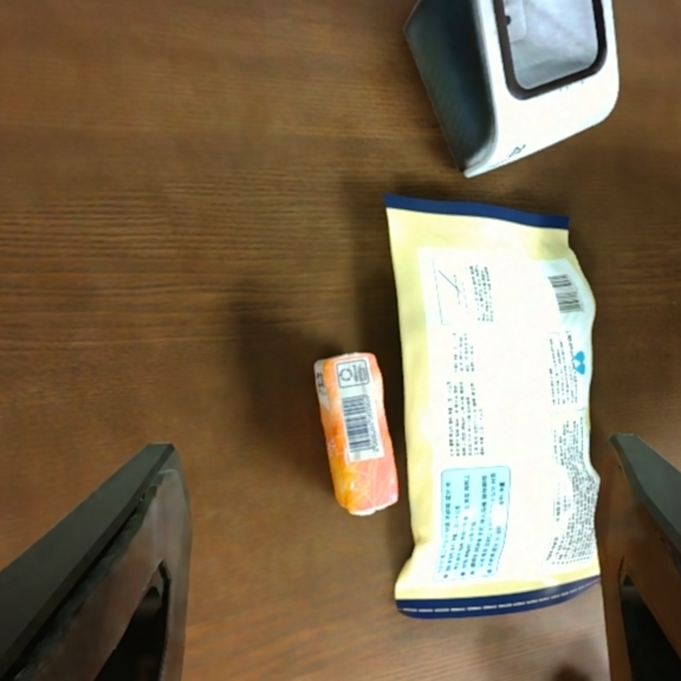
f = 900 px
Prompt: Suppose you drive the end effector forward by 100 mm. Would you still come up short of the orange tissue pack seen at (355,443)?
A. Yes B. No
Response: A

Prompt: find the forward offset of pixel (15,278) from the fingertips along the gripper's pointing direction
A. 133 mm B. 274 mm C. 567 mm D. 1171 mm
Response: B

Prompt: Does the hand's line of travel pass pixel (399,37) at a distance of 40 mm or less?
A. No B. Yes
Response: A

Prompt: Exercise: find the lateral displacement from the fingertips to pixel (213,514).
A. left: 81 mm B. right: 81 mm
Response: A

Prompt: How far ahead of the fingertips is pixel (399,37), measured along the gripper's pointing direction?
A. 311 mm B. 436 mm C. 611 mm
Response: B

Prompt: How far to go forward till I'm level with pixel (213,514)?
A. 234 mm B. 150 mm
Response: A

